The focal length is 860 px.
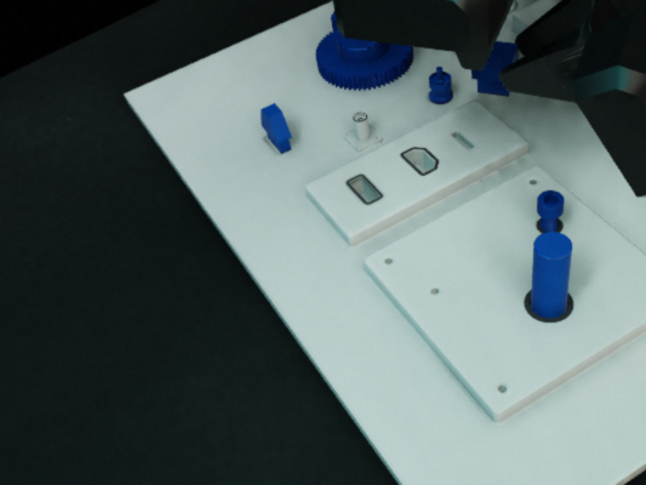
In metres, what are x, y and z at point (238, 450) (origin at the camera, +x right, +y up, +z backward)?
(-0.038, -0.093, -0.386)

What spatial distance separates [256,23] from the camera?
0.616m

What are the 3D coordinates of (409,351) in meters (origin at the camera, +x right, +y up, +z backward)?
(0.040, -0.050, -0.400)

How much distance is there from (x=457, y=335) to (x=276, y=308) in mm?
93

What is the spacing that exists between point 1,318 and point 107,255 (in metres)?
0.064

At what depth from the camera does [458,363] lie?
38.1cm

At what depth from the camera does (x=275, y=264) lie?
449mm

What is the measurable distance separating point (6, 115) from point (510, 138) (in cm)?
33.7

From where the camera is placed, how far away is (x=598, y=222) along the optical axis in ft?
1.391

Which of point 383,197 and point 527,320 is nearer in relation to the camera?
point 527,320

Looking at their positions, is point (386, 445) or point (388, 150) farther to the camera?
point (388, 150)

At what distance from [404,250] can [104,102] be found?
0.843 feet

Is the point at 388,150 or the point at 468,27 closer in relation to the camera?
the point at 468,27

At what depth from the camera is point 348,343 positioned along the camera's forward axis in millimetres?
408

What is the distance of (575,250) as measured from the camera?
1.359 ft

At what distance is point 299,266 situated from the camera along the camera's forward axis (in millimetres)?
446

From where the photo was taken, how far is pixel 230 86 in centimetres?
55.9
